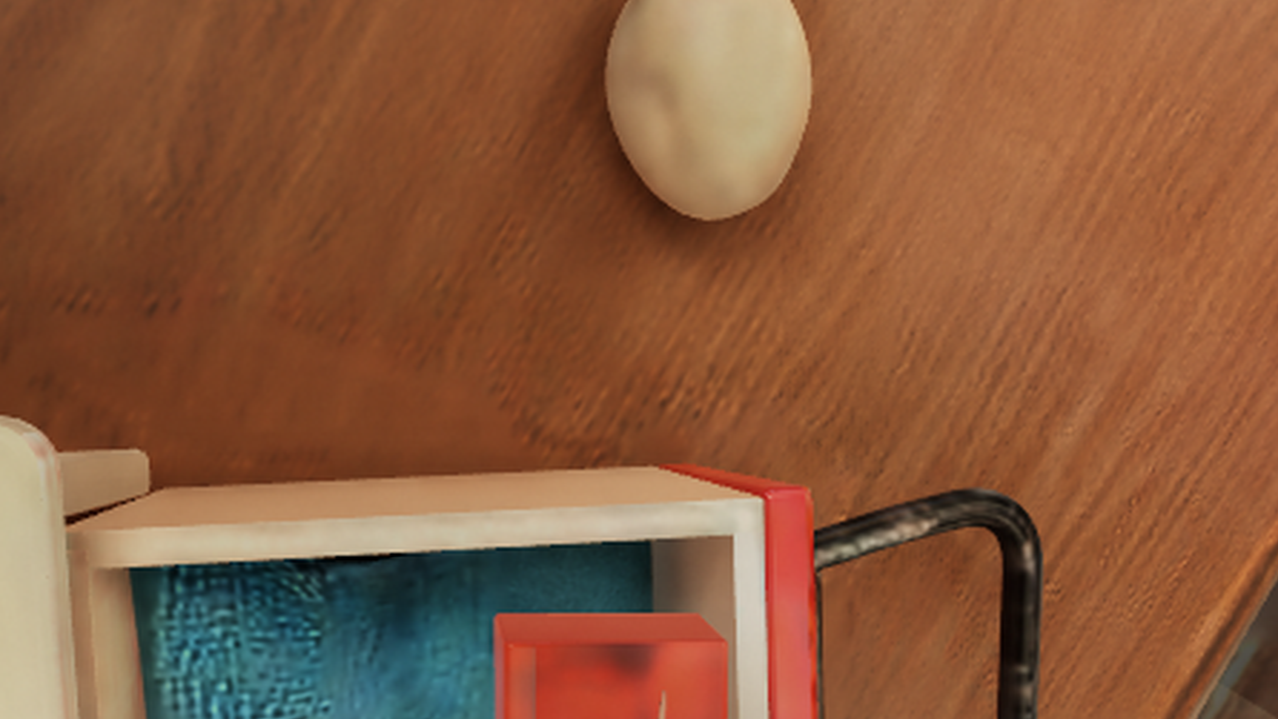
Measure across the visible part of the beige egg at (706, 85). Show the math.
Physical size: about 4.3 cm
Edge pixels: (605, 85), (810, 85)
Apparent size = 810 - 605 = 205 px
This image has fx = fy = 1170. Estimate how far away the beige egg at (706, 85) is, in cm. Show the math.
Distance = focal length * physical size / apparent size = 1170 * 4.3 / 205 = 24.5 cm
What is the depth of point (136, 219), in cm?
25.9
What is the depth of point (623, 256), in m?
0.273
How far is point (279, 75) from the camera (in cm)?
26.0
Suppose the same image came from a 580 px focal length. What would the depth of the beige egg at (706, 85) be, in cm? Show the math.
Distance = focal length * physical size / apparent size = 580 * 4.3 / 205 = 12.2 cm
